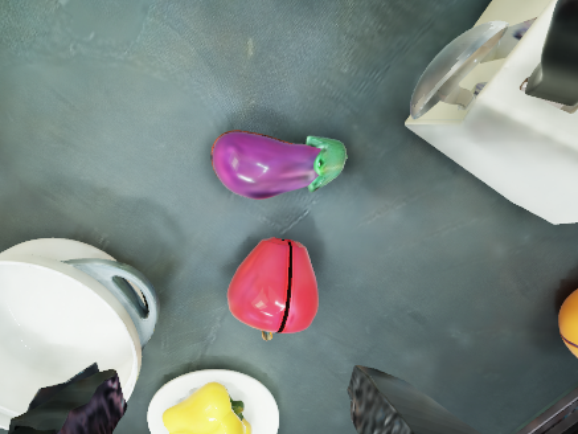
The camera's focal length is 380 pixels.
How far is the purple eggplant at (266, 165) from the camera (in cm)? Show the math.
Physical span ≈ 6.8 cm
Endpoints: (211, 161), (339, 172)
Apparent span = sqrt((339 - 211)^2 + (172 - 161)^2) = 128 px
Distance from the camera = focal length * physical span / apparent span = 380 * 6.8 / 128 = 20.2 cm
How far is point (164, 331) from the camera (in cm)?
26.6
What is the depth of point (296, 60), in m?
0.201
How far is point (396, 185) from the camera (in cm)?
22.7
